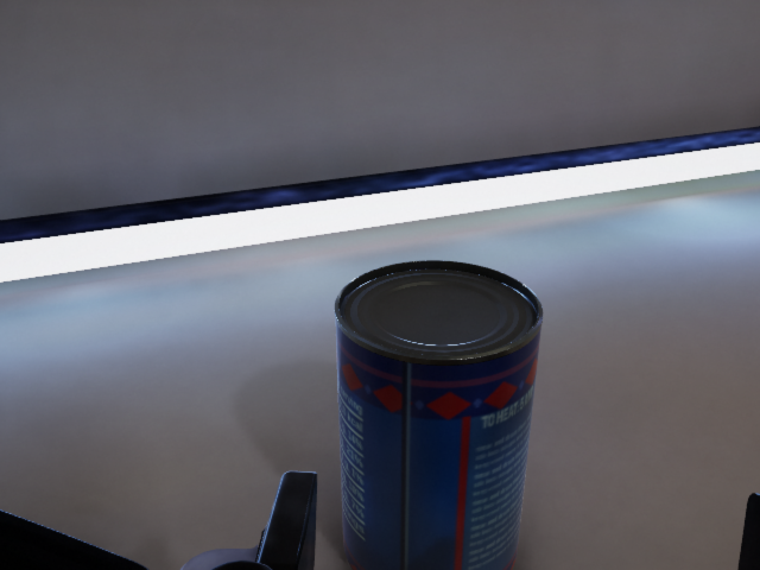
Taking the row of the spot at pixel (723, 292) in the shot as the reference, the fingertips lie below it.
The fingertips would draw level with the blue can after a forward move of 3 inches.
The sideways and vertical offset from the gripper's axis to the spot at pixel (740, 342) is 7 inches to the right and 2 inches down.
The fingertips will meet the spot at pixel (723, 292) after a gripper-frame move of 8 inches to the right, 1 inch down and 14 inches forward.
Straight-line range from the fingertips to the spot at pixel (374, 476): 4 inches.
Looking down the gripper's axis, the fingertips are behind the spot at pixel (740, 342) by 12 inches.
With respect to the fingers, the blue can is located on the left.
